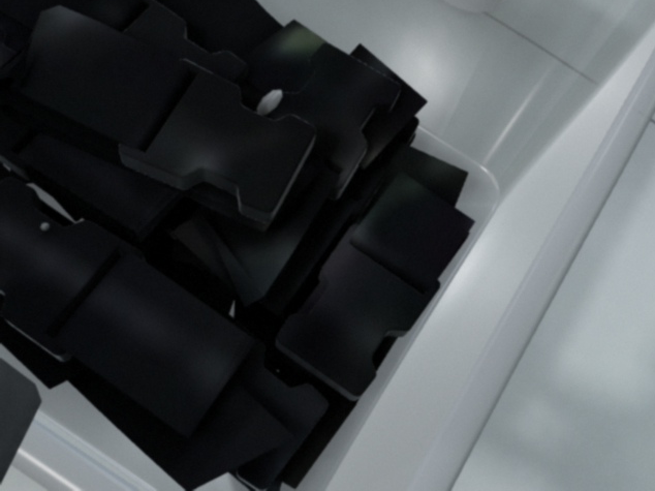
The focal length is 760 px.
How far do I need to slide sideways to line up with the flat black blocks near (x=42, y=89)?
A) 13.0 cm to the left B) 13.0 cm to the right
A
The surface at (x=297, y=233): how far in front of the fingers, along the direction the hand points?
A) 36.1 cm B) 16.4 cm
B
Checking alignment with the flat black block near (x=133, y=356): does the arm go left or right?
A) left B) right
A
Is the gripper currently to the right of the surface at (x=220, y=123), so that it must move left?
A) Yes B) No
A
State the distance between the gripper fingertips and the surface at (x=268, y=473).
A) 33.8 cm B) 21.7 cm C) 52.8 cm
B
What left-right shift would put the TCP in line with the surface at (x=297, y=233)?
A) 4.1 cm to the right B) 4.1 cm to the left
B
